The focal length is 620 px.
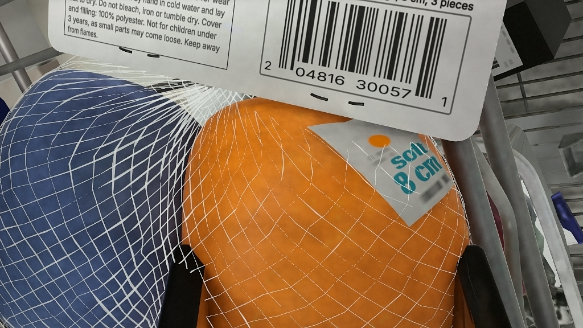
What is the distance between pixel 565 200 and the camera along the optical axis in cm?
77.0

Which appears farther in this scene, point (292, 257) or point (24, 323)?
point (24, 323)

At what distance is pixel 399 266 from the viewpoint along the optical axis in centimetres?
11.8

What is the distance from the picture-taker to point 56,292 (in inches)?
5.61

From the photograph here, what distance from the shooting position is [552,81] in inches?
33.70

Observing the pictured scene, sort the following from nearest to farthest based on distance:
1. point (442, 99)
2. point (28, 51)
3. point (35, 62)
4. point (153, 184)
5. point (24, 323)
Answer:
point (442, 99)
point (153, 184)
point (24, 323)
point (35, 62)
point (28, 51)

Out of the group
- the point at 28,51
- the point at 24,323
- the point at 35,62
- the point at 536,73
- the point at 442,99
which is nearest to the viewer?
the point at 442,99

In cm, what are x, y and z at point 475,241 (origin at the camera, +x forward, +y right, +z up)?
(14.8, 4.4, -1.8)

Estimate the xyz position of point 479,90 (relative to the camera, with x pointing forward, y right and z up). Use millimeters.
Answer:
(109, 33, 13)

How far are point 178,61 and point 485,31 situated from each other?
64 millimetres

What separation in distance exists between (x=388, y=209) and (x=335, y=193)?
0.011 metres

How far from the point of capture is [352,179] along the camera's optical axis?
117mm

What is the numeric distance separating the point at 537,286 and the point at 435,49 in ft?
0.309

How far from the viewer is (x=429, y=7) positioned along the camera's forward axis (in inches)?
4.32

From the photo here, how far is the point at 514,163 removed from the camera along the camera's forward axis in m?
0.163

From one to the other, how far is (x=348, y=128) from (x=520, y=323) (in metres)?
0.075

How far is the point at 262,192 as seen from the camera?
0.384 feet

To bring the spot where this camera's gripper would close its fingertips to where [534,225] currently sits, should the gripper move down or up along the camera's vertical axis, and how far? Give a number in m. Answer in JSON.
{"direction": "down", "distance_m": 0.050}

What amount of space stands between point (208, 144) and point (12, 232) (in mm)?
50

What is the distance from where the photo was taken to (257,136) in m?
0.121

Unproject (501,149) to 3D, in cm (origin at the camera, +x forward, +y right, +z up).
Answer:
(16.1, 5.4, 0.4)

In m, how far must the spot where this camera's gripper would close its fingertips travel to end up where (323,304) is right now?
0.023

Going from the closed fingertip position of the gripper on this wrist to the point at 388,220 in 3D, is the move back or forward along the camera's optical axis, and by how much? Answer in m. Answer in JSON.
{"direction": "back", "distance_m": 0.023}

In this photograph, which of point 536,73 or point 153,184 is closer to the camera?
point 153,184

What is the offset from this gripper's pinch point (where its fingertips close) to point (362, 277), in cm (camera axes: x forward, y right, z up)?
(-2.4, 0.5, 0.2)

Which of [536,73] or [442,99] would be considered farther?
[536,73]

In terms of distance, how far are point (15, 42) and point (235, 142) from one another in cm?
129.4
